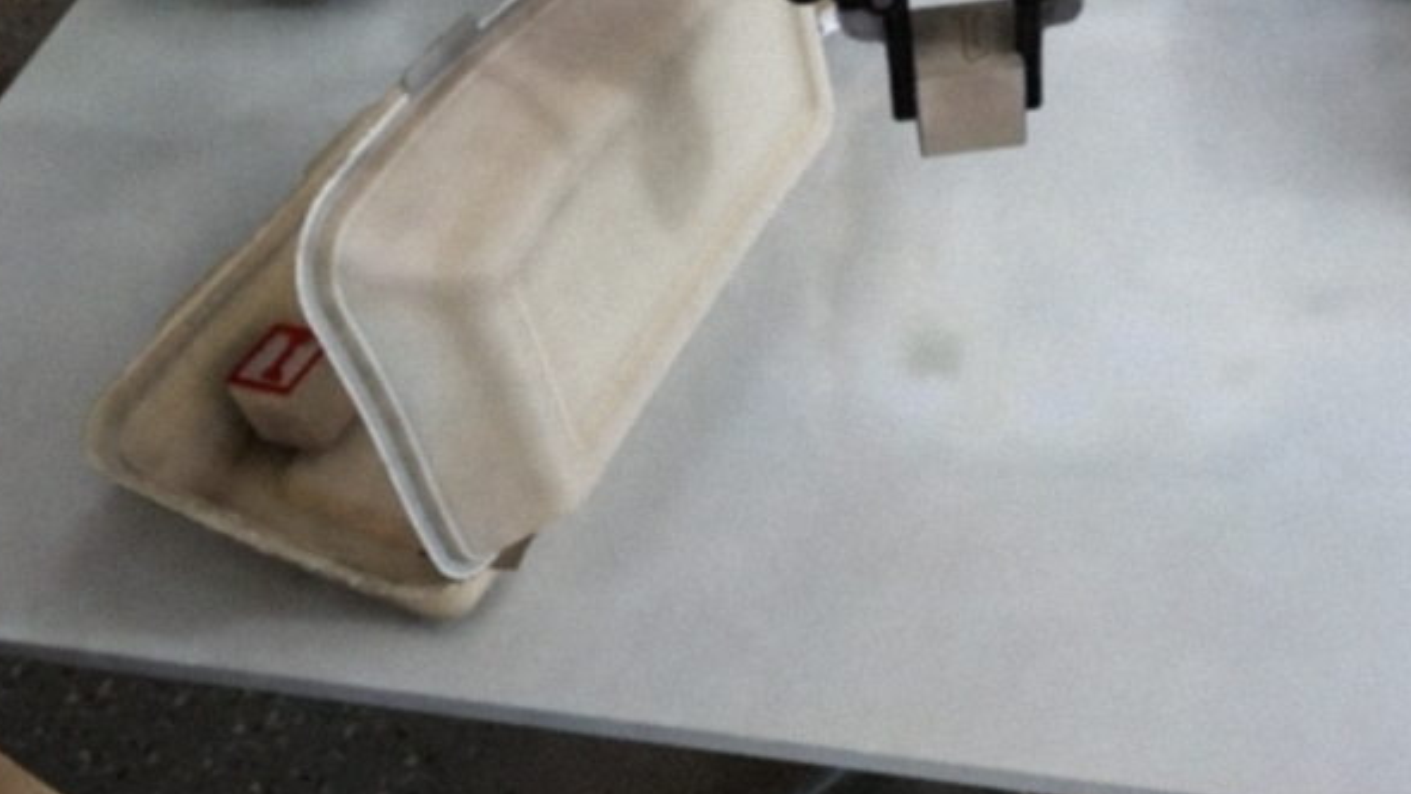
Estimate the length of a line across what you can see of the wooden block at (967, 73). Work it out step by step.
True size ~ 4.1 cm
Edges: (959, 2), (977, 150)
Size in pixels = sqrt((977 - 959)**2 + (150 - 2)**2) = 149 px
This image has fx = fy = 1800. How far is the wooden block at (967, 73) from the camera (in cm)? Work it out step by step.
Distance from the camera = focal length * true size / size in pixels = 1800 * 4.1 / 149 = 49.5 cm
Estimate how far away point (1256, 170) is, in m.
0.720
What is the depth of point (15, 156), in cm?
75.1
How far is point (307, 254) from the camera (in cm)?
44.6
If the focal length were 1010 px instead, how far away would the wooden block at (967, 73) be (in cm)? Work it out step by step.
Distance from the camera = focal length * true size / size in pixels = 1010 * 4.1 / 149 = 27.8 cm
